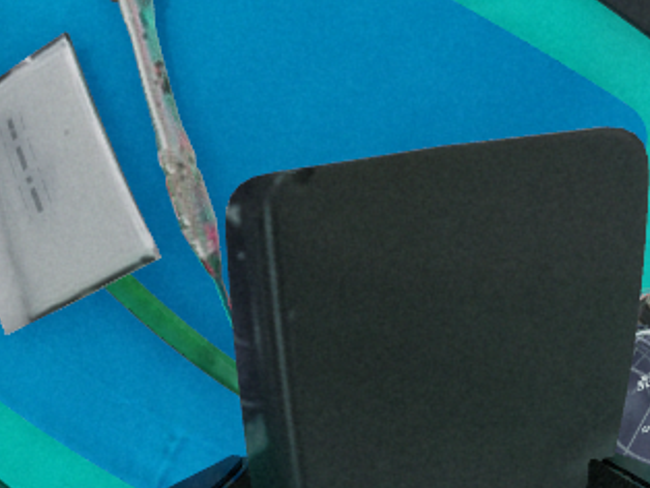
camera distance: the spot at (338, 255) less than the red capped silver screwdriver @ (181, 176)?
Yes.

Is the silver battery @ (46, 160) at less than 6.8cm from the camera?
No.

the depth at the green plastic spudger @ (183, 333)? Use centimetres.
16.0cm.

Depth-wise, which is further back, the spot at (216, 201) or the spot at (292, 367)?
The spot at (216, 201).

